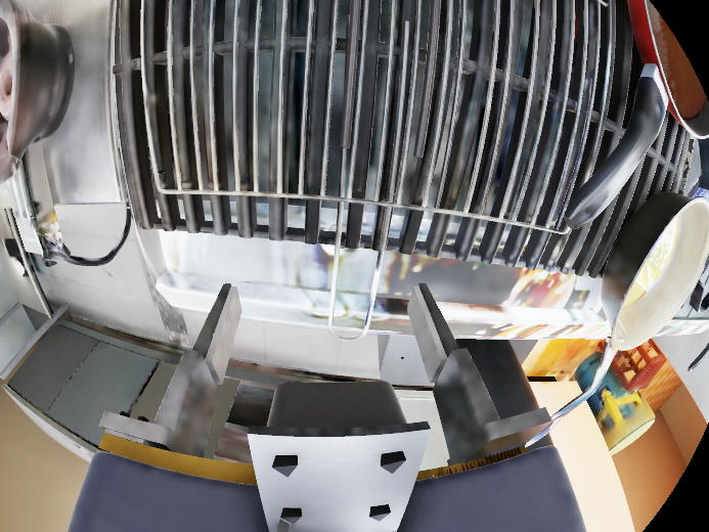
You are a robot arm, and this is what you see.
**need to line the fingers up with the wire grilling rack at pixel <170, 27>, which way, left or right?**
Left, judging by the image.

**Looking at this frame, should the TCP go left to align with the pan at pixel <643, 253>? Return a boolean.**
false

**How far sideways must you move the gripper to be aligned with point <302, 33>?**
Approximately 0.017 meters left.

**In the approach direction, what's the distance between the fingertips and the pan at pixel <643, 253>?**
0.006 meters from the fingertips.

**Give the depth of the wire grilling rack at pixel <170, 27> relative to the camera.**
0.129 meters or so.

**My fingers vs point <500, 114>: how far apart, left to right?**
My estimate is 0.112 meters right.

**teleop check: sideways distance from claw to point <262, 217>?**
For point <262, 217>: 0.056 meters left.

